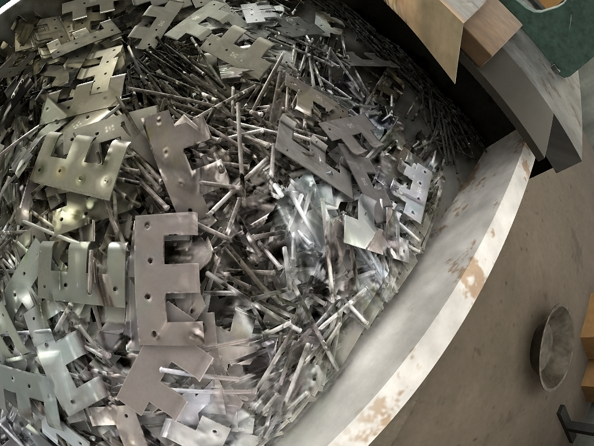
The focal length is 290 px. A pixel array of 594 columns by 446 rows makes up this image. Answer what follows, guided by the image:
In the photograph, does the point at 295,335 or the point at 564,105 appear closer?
the point at 295,335

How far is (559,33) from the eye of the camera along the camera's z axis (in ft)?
1.12

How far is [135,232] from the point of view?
199mm

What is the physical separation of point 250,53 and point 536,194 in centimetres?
179.0

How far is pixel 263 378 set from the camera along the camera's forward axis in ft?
0.71

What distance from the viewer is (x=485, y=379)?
93.0 centimetres

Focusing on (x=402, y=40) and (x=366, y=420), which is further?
(x=402, y=40)

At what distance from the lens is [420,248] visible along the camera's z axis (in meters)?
0.33

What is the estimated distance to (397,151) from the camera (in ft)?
1.21

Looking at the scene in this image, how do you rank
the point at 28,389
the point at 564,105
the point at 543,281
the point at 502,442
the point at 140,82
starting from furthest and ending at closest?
1. the point at 543,281
2. the point at 502,442
3. the point at 564,105
4. the point at 140,82
5. the point at 28,389

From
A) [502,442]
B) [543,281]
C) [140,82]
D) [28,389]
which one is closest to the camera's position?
[28,389]

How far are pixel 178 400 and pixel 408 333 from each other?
192 millimetres

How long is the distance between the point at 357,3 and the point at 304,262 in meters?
0.49

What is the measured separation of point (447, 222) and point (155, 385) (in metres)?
0.37

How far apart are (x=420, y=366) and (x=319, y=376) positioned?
9.0 centimetres

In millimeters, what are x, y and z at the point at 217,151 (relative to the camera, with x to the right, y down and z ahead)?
(-68, -61, 237)

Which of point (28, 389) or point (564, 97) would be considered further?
point (564, 97)

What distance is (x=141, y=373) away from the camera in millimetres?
180

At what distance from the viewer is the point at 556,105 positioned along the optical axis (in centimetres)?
33.3

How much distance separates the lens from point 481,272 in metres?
0.23

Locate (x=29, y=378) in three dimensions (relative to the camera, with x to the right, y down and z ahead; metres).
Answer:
(-0.242, 0.141, 0.155)

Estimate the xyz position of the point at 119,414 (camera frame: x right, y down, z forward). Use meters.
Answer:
(-0.150, 0.162, 0.175)

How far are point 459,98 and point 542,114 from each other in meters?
0.16
